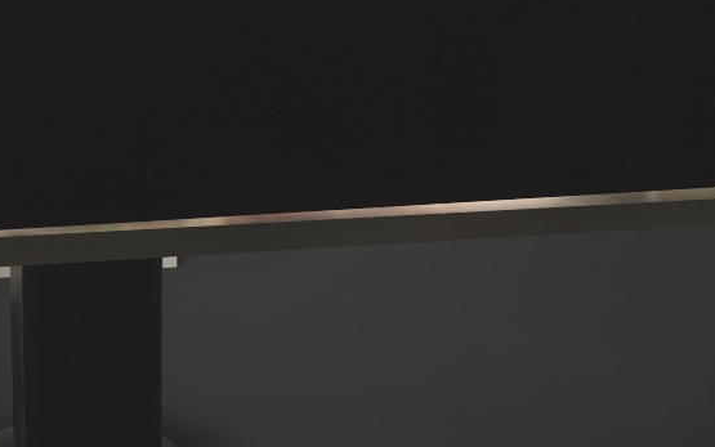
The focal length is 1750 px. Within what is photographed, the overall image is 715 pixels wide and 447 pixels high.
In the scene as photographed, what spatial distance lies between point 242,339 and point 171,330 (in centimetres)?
14.0

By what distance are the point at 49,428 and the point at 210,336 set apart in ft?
3.96

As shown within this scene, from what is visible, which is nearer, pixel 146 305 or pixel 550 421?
pixel 146 305

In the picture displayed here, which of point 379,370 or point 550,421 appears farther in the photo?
point 379,370

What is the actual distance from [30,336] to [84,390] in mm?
95

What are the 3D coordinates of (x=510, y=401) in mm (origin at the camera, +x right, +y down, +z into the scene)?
(267, 309, 3035)

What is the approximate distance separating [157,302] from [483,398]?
3.579 feet

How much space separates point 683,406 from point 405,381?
1.604 feet

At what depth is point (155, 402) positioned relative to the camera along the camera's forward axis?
2.11 meters

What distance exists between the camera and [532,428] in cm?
292.7

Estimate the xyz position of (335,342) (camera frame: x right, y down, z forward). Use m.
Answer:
(-0.041, 0.222, 3.279)

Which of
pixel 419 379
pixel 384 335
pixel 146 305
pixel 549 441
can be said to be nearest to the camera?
pixel 146 305

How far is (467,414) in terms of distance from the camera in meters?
2.97

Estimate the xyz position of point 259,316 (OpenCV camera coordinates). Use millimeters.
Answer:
(-190, 180, 3397)

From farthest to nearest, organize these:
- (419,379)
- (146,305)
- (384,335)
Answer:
(384,335) → (419,379) → (146,305)

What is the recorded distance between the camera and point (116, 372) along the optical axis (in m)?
2.08

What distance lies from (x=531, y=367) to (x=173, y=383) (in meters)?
0.65

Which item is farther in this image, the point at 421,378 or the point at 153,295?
the point at 421,378

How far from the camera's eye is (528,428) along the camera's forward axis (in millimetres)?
2926

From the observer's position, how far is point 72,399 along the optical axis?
6.809 feet

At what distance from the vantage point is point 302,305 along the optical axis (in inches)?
136.30

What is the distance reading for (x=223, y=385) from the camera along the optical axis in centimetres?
305.6

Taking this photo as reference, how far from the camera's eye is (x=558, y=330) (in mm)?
3381
